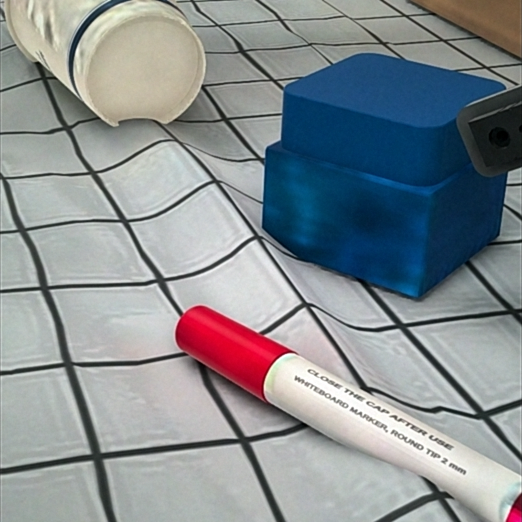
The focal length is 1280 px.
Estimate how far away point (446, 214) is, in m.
0.42
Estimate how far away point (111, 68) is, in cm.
52.7
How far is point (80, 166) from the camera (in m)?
0.51
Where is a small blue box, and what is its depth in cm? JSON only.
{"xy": [366, 181], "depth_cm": 41.3}
